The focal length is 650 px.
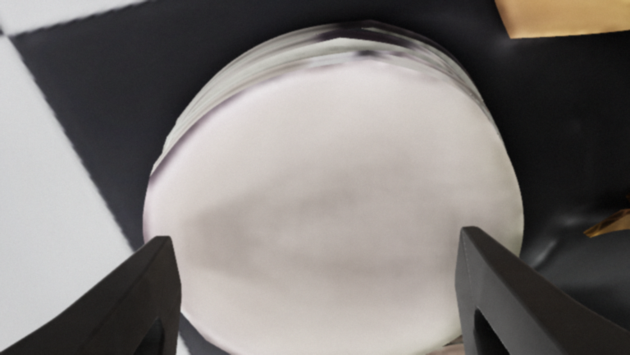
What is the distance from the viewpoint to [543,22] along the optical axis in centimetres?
11.7

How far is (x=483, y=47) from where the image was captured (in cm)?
12.3

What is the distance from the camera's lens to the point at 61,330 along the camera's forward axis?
0.080 m

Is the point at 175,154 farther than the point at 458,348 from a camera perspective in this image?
No

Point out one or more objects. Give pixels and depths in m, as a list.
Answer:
- white disc (331, 44): 0.109 m

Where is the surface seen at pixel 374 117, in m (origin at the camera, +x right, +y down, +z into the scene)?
(0.010, -0.010, 0.108)

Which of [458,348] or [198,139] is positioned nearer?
[198,139]

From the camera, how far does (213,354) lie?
173 mm

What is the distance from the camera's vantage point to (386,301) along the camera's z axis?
0.133 metres

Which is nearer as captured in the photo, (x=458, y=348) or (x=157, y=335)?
(x=157, y=335)

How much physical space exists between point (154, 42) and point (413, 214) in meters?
0.058

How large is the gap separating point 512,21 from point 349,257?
0.053 metres

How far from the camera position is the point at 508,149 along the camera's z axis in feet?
0.447

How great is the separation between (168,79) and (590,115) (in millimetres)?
85

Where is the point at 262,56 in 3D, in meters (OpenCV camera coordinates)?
(-0.009, -0.021, 0.112)

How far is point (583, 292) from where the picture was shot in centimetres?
16.1

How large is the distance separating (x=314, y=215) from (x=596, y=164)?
0.064 m

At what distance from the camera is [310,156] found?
112 mm
